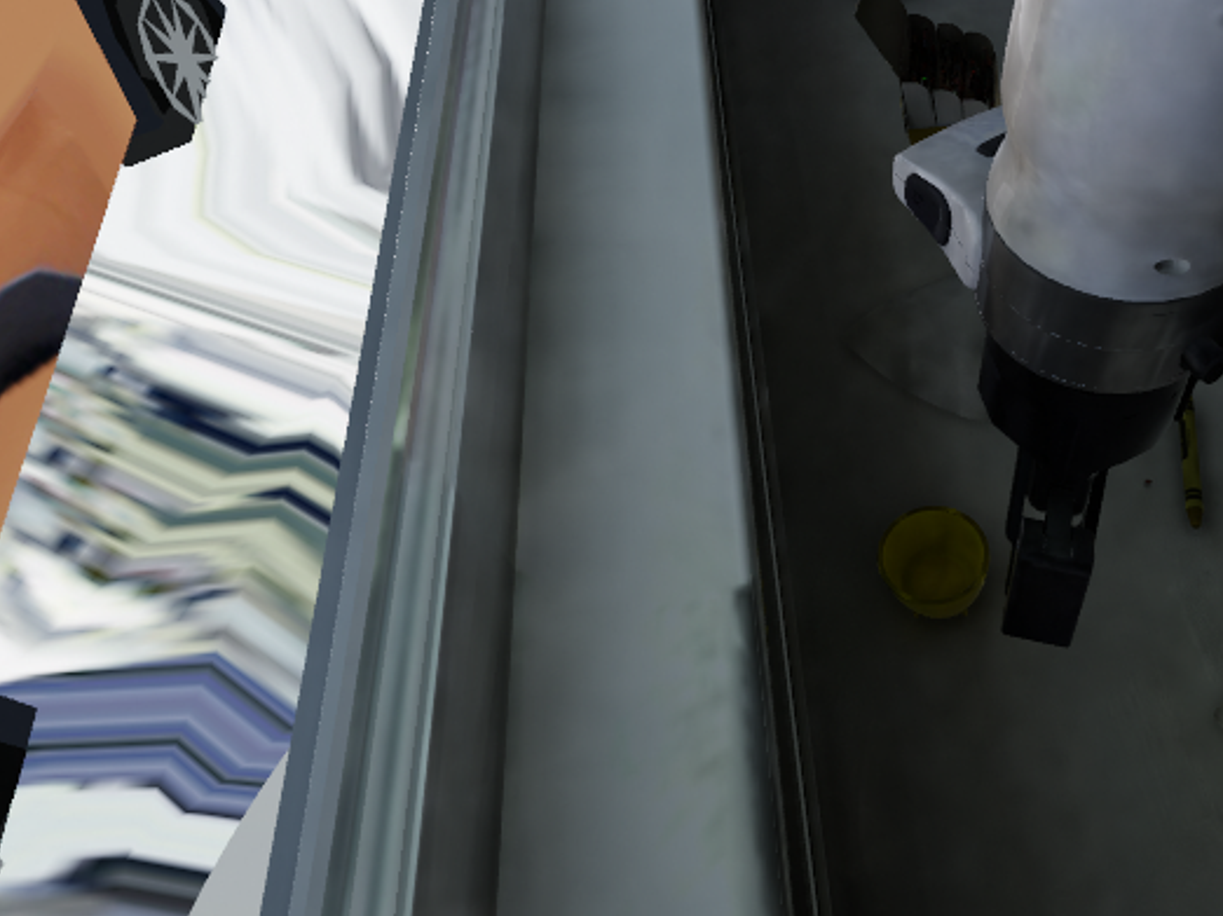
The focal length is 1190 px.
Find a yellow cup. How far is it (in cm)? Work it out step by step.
Position in the image: (940, 549)
Endpoints: (933, 506), (933, 617)
Apparent span = 617 - 506 = 111 px
Physical span ≈ 6.1 cm
Depth = focal length · physical span / apparent span = 1190 · 6.1 / 111 = 65.4 cm
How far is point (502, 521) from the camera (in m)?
0.40
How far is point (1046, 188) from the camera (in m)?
0.35
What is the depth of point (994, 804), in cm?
58.3
